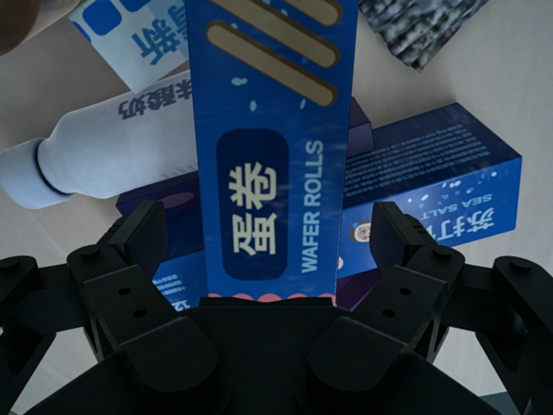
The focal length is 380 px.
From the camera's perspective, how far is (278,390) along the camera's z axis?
2.57 inches

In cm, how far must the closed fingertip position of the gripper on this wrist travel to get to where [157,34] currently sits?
9.3

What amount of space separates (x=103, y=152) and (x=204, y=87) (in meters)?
0.078

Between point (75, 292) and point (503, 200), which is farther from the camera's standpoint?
point (503, 200)

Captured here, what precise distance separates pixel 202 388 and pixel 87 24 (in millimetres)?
161

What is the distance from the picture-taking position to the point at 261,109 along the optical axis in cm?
13.1

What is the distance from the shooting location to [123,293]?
0.269 ft

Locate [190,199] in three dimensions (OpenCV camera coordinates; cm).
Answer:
(-4.8, -0.4, 21.3)

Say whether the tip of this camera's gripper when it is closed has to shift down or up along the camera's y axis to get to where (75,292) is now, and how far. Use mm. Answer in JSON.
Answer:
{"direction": "down", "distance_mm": 18}

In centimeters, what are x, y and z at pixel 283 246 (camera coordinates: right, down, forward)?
(0.3, 1.5, 15.2)

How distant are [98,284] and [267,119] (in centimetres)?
7.7

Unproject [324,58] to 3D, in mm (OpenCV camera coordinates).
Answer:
(16, -49, 125)

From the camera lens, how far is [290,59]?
125 millimetres

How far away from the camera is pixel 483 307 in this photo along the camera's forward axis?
0.101 metres

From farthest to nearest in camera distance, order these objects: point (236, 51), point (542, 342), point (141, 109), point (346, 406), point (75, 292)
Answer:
point (141, 109) → point (236, 51) → point (75, 292) → point (542, 342) → point (346, 406)

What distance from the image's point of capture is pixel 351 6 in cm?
11.9

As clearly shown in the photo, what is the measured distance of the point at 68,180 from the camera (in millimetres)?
188

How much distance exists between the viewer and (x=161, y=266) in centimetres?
20.0

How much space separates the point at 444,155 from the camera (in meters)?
0.194

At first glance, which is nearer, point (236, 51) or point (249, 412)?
point (249, 412)

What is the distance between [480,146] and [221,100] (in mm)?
136

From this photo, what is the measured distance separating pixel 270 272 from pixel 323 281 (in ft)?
0.073

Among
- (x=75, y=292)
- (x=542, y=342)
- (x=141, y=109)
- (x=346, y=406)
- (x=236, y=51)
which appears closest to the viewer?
(x=346, y=406)

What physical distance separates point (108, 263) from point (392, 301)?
0.234ft

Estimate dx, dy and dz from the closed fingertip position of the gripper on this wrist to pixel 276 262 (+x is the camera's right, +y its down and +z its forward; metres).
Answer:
(0.003, 0.018, 0.001)

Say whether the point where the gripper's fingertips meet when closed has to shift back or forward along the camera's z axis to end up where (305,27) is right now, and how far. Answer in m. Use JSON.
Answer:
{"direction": "back", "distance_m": 0.033}

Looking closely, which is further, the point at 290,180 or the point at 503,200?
the point at 503,200
